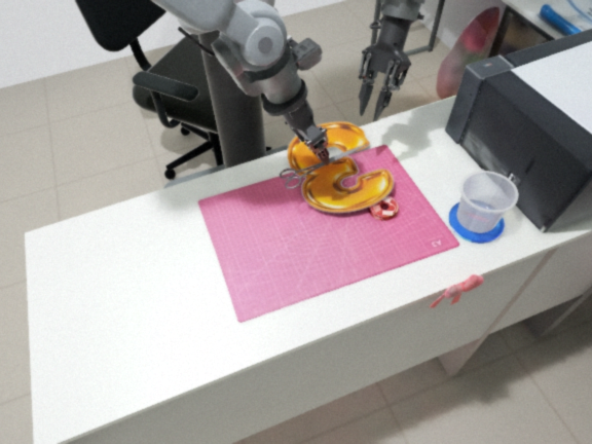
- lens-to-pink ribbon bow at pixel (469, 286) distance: 84cm
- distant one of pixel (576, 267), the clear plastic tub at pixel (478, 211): pixel (576, 267)
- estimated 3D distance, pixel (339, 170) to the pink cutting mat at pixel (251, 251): 28cm
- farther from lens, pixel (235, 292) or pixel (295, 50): pixel (235, 292)
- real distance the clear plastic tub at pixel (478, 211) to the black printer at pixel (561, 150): 17cm
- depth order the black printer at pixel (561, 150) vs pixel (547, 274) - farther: pixel (547, 274)
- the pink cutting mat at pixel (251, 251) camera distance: 90cm
